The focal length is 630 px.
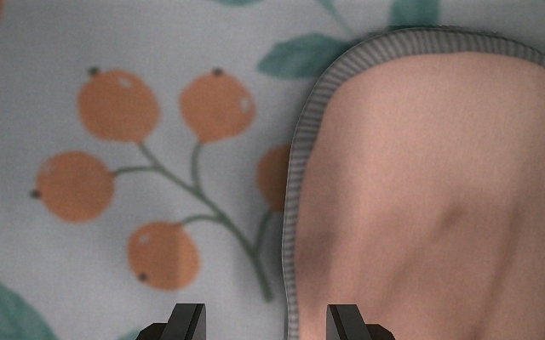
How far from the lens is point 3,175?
6.95 inches

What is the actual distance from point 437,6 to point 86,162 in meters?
0.105

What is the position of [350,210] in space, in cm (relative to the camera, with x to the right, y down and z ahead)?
(2.1, 1.1, 17.0)

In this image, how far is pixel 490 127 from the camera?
0.166 m

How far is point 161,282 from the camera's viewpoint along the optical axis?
0.180 metres

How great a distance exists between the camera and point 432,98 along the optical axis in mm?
166

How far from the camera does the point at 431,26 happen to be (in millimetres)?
170

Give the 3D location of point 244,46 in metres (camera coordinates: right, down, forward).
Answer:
(-0.007, -0.033, 0.171)

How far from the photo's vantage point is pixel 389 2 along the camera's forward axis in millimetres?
169

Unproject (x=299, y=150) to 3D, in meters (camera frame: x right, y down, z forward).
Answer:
(0.007, -0.005, 0.169)

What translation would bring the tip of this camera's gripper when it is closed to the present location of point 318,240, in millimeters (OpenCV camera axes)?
(14, -24, 22)

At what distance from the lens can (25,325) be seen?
7.19 inches

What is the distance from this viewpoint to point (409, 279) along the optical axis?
0.565 ft

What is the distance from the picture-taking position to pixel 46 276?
181 millimetres

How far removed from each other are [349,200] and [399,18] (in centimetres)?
5.1

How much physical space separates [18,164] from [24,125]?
0.037 feet

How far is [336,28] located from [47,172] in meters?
0.089

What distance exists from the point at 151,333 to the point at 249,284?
0.043 metres

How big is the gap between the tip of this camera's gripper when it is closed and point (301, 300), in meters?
0.027

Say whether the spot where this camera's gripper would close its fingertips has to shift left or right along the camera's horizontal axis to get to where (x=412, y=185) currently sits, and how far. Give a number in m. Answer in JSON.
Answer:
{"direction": "right", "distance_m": 0.039}

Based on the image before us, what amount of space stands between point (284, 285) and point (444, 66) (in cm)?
7.3
